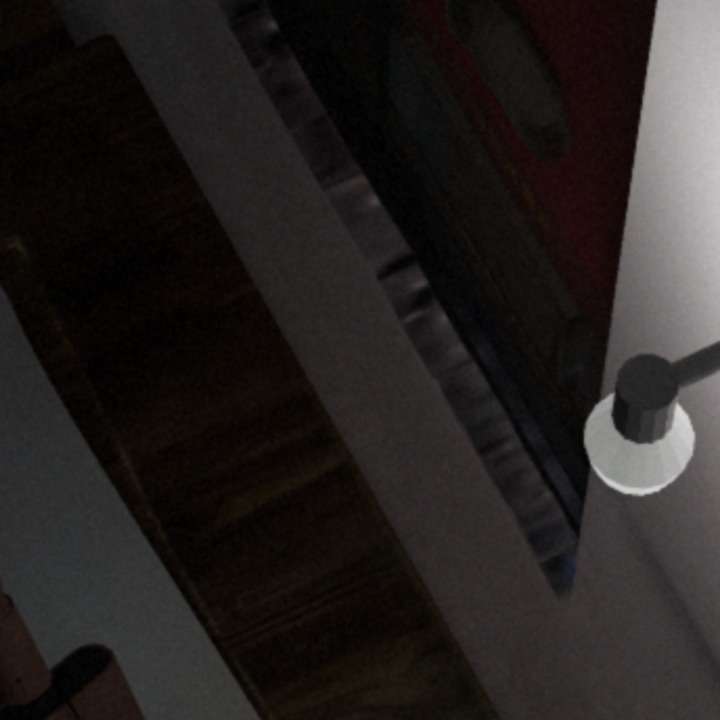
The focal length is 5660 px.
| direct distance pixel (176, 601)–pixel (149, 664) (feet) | 0.2 |
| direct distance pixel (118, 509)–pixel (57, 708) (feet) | 1.4 |
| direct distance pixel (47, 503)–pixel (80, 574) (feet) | 0.2 |
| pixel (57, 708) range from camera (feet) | 14.3 |
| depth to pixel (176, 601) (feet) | 15.6 |
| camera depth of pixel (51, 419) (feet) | 15.8 |
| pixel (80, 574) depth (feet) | 15.6 |
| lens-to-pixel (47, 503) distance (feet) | 15.7 |
